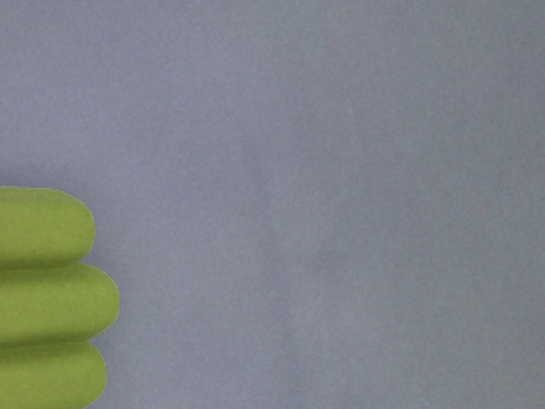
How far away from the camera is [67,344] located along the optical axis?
21.7cm

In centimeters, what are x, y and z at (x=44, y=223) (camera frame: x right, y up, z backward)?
(-5.4, -0.5, -20.7)

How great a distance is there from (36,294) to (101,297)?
1.8 cm

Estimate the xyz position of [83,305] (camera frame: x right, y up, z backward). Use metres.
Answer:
(-0.046, -0.025, -0.214)

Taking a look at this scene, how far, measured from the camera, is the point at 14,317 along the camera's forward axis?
202 millimetres

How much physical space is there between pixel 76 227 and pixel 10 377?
3.8 cm

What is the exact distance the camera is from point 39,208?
207mm

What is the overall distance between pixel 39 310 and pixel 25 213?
0.075 feet

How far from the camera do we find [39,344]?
0.212 metres

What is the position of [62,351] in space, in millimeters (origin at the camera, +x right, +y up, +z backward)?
(-51, -35, -214)

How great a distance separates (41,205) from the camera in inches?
8.20

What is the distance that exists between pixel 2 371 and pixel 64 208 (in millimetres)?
40

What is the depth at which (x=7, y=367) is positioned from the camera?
201 millimetres

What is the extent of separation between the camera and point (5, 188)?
0.209 metres

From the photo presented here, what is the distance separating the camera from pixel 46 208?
0.209 metres

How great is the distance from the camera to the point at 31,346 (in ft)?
0.693
